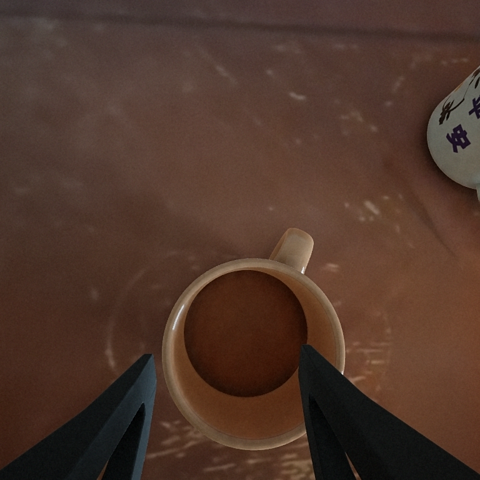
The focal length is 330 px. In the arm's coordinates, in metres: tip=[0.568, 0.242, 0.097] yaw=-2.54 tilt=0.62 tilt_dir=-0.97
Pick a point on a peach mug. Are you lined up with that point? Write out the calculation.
Peach mug: pixel (270, 309)
Going straight down, the gripper lands at: (229, 330)
Gap right in the picture ≈ 0.030 m
Gap up in the picture ≈ 0.014 m
Picture right, in the arm's axes = (cos(yaw), sin(yaw)) = (cos(-2.54), sin(-2.54)) = (-0.824, -0.566)
Picture up, in the arm's axes = (-sin(yaw), cos(yaw)) = (0.566, -0.824)
Move = gap right × picture right + gap up × picture up = 0.030 × (-0.824, -0.566) + 0.014 × (0.566, -0.824) = (-0.017, -0.029) m
Target = tip + move = (0.568, 0.242) + (-0.017, -0.029) = (0.551, 0.213) m
Distance to move = √((-0.017)² + (-0.029)²) = 0.034 m
Lined up (within 0.02 m)? 0.034 ≥ 0.02, so no
